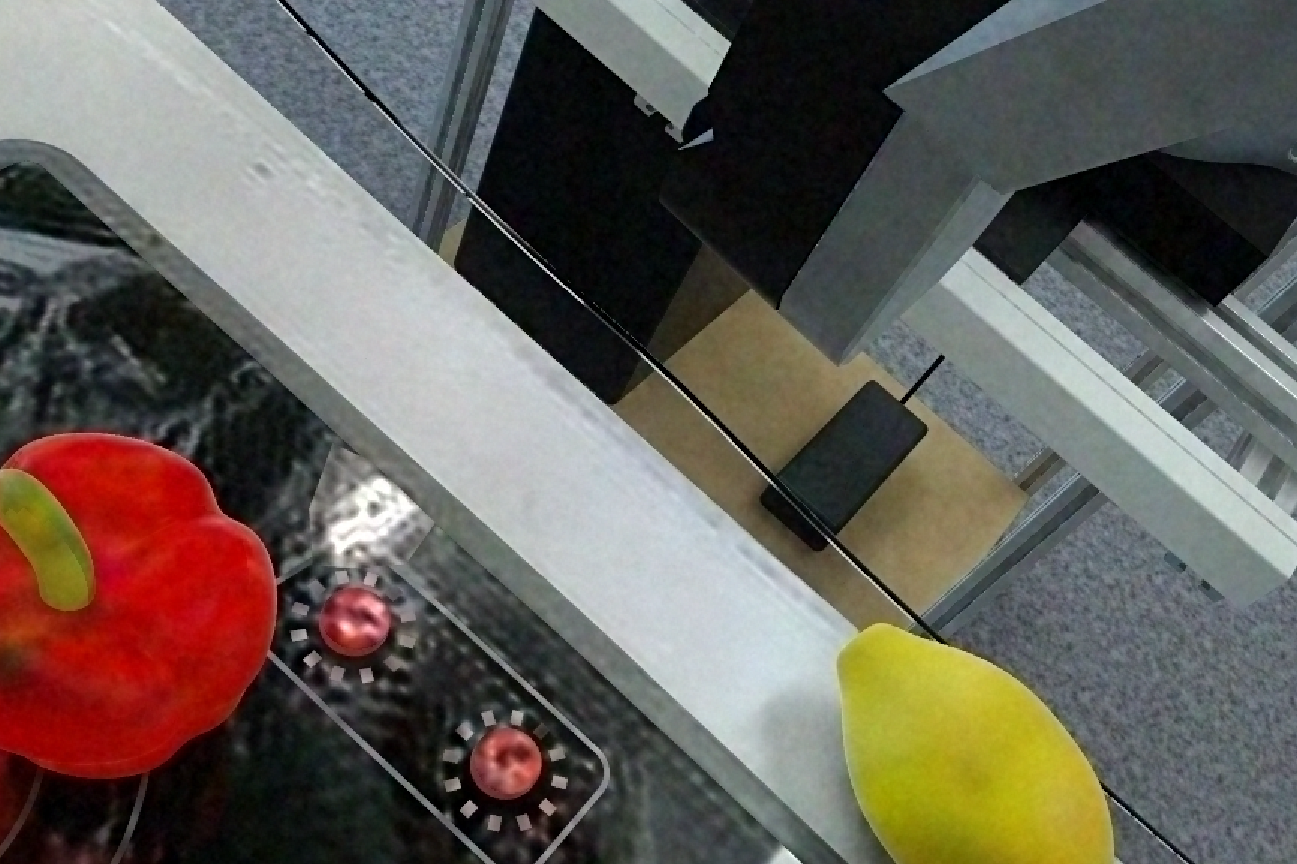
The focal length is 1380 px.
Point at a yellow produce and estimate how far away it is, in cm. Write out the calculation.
Position in the image: (950, 743)
Edges: (897, 863), (1069, 734)
Size in the image = √((1069 - 897)² + (863 - 734)²) = 215 px
Real size ≈ 3.8 cm
Distance = focal length · real size / size in the image = 1380 · 3.8 / 215 = 24.4 cm
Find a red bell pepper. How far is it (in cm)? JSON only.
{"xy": [166, 608], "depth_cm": 18.1}
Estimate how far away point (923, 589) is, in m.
1.008
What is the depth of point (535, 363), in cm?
29.1
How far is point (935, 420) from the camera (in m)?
1.099
